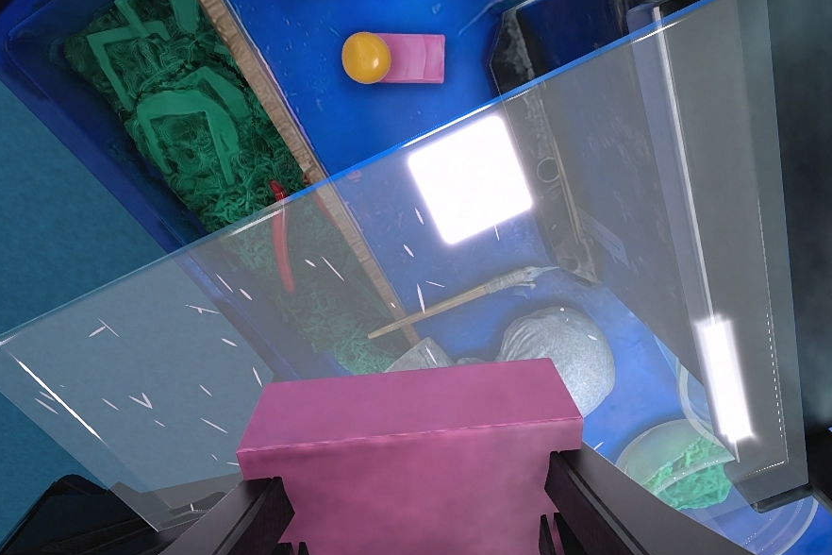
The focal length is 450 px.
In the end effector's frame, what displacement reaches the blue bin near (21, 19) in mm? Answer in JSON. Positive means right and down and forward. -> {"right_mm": -209, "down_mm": -103, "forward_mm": 226}
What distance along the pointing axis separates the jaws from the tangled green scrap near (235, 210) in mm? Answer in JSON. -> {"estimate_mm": 275}
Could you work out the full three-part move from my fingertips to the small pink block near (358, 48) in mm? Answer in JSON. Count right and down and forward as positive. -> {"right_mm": -19, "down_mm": -84, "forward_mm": 147}
